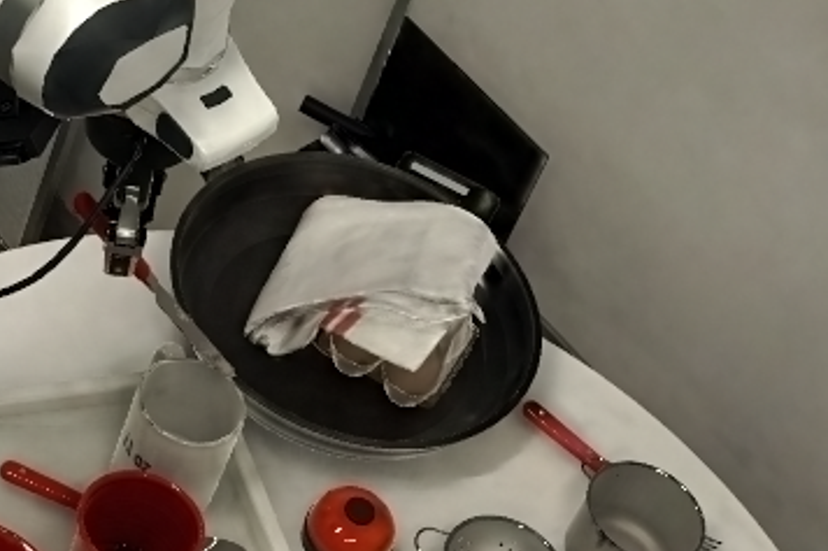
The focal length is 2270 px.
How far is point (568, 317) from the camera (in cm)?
212.2
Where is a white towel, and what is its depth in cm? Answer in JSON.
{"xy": [419, 275], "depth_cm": 178.1}
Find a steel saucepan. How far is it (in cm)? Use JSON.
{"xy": [622, 531], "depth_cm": 178.7}
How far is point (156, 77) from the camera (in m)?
1.316
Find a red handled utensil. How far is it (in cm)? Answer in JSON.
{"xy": [222, 363], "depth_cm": 163.3}
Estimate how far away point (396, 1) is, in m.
2.175
